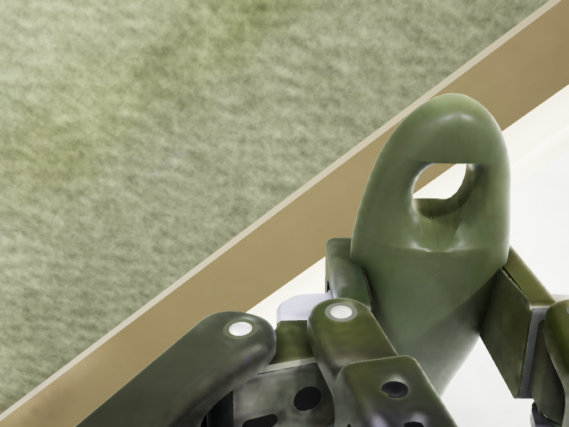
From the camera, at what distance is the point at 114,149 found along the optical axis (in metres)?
0.722

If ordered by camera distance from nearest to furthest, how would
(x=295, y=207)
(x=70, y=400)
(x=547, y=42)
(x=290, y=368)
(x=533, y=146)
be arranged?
(x=290, y=368), (x=533, y=146), (x=547, y=42), (x=295, y=207), (x=70, y=400)

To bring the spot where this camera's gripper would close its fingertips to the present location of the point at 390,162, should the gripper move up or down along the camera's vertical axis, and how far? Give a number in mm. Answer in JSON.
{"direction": "up", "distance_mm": 24}

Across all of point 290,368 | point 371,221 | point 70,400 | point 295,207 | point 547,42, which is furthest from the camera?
point 70,400

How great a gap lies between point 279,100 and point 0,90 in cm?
28.5

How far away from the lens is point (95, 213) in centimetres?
75.4

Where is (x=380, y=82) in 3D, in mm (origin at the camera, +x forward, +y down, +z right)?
(690, -133, 97)

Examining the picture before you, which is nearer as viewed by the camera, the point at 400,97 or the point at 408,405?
the point at 408,405

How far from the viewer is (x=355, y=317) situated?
0.122 meters

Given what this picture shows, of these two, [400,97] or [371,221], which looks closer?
[371,221]

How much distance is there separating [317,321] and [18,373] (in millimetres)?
822

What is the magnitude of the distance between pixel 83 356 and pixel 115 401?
1.887 feet

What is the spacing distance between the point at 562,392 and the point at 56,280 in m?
0.738

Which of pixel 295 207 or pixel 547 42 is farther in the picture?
pixel 295 207

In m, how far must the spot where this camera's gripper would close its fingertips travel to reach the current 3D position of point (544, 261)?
0.115

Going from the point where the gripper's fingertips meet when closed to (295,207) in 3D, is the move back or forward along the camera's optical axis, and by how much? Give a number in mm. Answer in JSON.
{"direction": "forward", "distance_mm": 396}

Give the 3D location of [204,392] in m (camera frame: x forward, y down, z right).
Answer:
(0.103, 0.027, -0.012)

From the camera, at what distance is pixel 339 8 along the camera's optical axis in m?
0.658

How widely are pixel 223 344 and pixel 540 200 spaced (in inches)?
6.93

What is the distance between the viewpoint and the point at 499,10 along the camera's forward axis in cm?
65.9

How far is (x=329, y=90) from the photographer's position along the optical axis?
693mm

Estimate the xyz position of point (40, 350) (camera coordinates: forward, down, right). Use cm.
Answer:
(83.3, 16.8, -29.9)

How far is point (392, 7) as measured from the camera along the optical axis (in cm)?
65.8

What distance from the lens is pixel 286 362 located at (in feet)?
0.387

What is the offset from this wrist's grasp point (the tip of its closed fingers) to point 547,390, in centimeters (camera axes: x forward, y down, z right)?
(-4.2, 1.9, 1.7)

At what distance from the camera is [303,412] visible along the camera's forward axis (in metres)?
0.122

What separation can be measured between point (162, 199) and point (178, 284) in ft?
0.549
